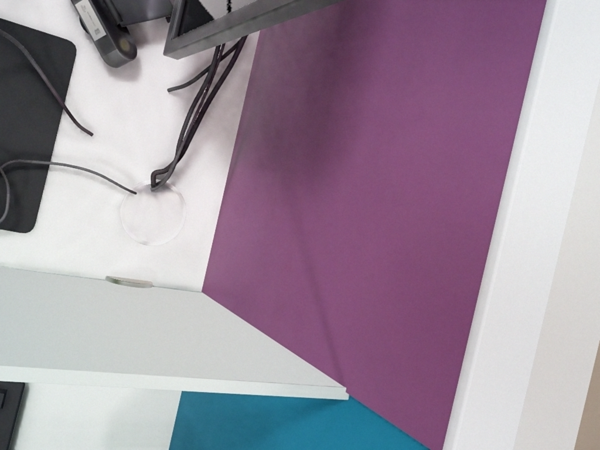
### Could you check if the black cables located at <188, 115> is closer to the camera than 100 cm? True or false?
true

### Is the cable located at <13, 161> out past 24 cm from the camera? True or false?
true

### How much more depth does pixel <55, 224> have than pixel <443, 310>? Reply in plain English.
It's 26.1 cm farther away.

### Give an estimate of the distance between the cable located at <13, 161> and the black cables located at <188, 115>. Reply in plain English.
Around 15.9 cm, point to point.

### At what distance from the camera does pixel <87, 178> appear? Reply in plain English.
63.6 cm.

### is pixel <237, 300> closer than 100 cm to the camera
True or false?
true

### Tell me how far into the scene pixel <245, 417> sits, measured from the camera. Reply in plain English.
The depth is 56.3 cm.

